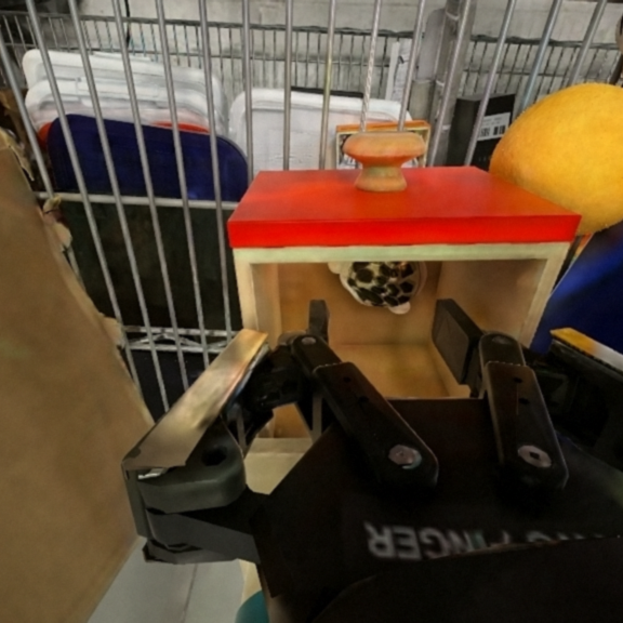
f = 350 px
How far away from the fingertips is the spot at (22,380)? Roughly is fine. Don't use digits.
twenty centimetres

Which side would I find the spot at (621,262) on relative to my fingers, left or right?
right

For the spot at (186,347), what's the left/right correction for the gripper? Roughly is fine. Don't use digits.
left: thirteen centimetres

